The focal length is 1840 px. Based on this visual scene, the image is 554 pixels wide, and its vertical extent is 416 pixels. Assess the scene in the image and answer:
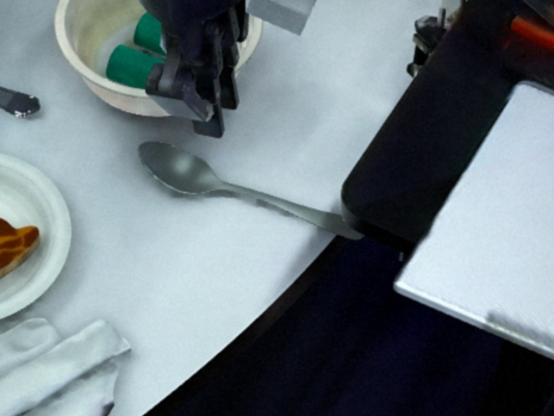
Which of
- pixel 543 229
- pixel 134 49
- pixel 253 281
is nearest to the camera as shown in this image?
pixel 543 229

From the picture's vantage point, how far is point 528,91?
1201mm

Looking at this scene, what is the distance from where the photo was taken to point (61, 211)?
129.9 cm

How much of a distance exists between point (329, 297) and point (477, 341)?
18.2 cm

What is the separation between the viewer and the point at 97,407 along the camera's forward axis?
47.40 inches

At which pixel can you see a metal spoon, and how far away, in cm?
[192, 178], 134.0 cm

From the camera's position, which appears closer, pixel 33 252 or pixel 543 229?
pixel 543 229

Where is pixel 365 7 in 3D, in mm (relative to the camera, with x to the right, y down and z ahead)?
(70, -159, 1451)

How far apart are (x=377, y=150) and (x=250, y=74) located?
0.830ft

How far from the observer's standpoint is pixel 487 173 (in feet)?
3.80

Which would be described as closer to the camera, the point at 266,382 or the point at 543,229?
the point at 543,229

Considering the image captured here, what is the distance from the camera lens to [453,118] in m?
1.20

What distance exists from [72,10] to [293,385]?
2.768 ft

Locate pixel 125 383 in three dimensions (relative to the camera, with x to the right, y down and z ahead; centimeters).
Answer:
(-10.2, 11.8, 123.6)

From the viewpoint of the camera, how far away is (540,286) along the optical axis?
43.56 inches

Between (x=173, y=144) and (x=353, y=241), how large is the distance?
902 millimetres

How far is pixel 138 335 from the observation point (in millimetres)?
1259

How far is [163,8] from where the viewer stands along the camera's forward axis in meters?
1.15
